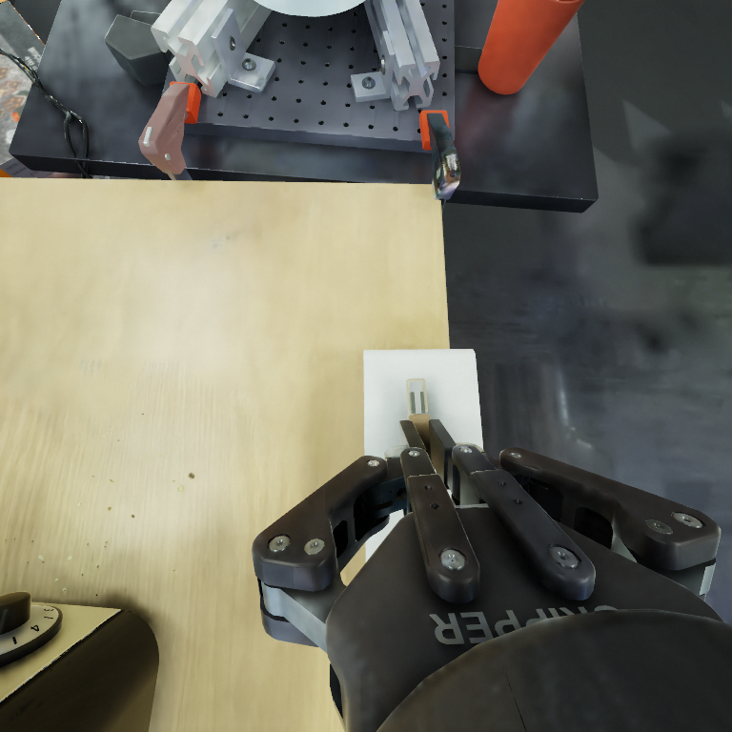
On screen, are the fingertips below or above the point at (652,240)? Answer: below
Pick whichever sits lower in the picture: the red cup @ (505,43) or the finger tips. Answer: the finger tips
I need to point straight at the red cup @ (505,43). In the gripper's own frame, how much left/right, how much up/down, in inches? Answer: right 4.2, then up 12.8
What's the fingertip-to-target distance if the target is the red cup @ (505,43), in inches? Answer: 15.2
